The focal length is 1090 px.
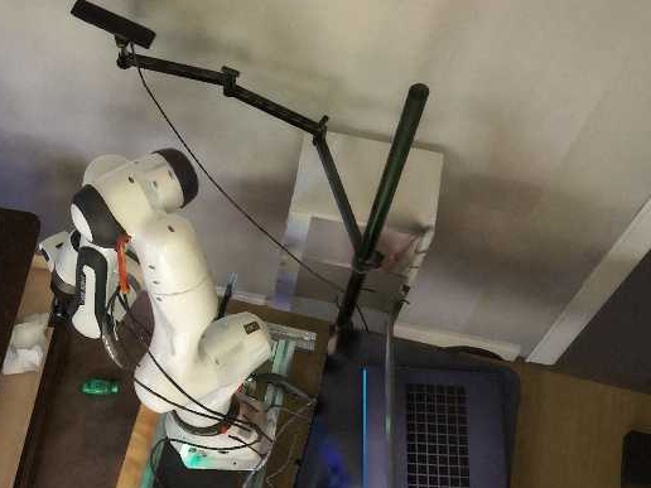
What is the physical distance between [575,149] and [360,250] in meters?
0.611

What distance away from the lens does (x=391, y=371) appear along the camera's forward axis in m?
1.847

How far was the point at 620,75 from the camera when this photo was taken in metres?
2.126

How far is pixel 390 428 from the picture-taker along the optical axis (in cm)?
180.1

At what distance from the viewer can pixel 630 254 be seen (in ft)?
8.824

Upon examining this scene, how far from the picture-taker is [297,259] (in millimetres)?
2398

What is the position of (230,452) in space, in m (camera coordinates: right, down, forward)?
(-0.188, 0.411, 2.148)

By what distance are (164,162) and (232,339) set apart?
0.335 m

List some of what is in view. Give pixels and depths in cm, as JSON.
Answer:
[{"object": "open laptop computer", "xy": [427, 472], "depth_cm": 201.8}]

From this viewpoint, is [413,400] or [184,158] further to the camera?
[413,400]

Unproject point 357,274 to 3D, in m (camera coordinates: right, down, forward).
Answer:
(0.063, 0.059, 2.121)

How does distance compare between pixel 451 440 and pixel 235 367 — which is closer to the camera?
pixel 235 367

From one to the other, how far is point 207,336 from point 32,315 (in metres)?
0.752

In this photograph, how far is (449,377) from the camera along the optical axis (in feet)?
6.931

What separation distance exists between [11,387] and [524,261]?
1309 millimetres

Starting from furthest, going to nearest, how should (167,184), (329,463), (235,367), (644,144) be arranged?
(644,144) → (329,463) → (235,367) → (167,184)

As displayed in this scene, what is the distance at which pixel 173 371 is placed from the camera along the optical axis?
1.836m

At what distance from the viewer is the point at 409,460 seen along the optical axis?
79.67 inches
